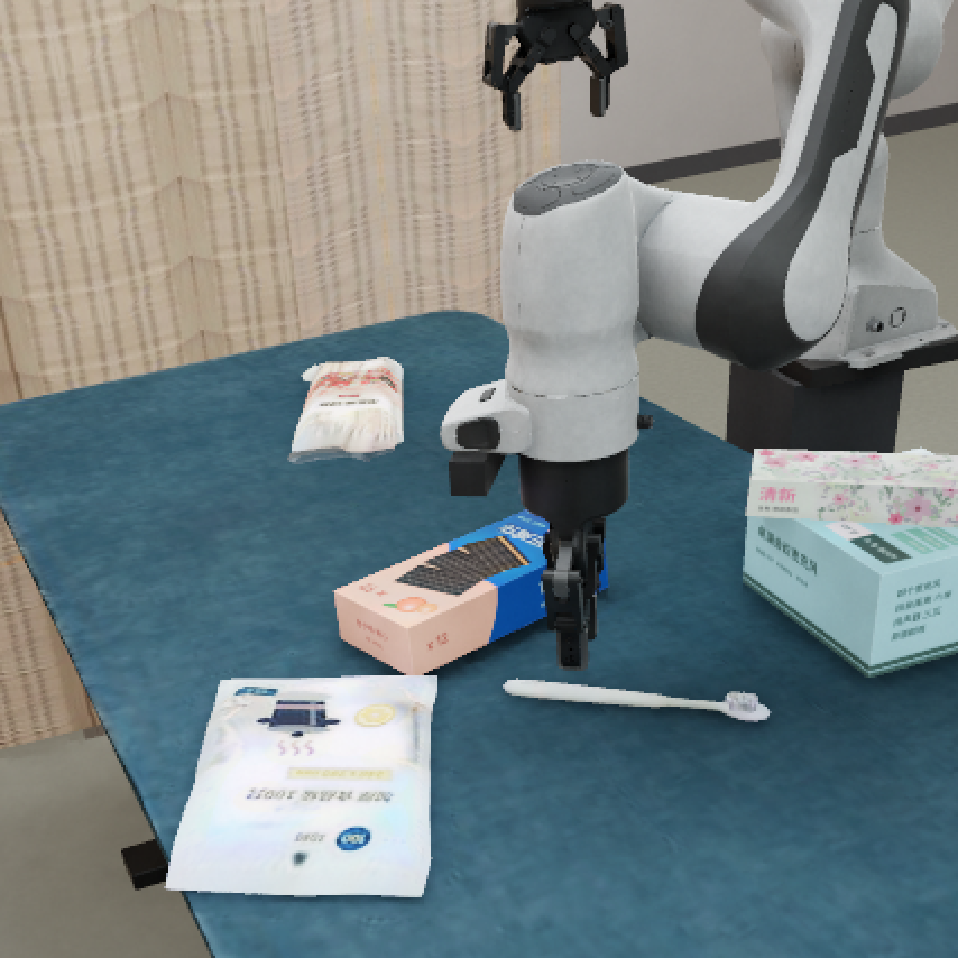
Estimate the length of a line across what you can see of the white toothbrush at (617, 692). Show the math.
True size ~ 19.1 cm
Edges: (507, 681), (769, 709)
Size in the image = sqrt((769 - 507)**2 + (709 - 681)**2) = 263 px
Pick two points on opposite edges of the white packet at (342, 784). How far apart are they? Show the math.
True size ~ 16.9 cm
Edges: (195, 782), (430, 786)
Size in the image = sqrt((430 - 195)**2 + (786 - 782)**2) = 235 px
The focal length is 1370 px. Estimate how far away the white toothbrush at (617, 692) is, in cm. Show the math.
Depth = focal length * true size / size in the image = 1370 * 19.1 / 263 = 99.5 cm
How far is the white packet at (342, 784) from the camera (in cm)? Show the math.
Depth = focal length * true size / size in the image = 1370 * 16.9 / 235 = 98.5 cm
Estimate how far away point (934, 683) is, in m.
1.011
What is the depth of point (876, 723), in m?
0.975
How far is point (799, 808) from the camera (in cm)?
90.2
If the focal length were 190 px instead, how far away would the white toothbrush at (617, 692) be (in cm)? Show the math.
Depth = focal length * true size / size in the image = 190 * 19.1 / 263 = 13.8 cm
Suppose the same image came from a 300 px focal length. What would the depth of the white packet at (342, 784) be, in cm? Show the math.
Depth = focal length * true size / size in the image = 300 * 16.9 / 235 = 21.6 cm
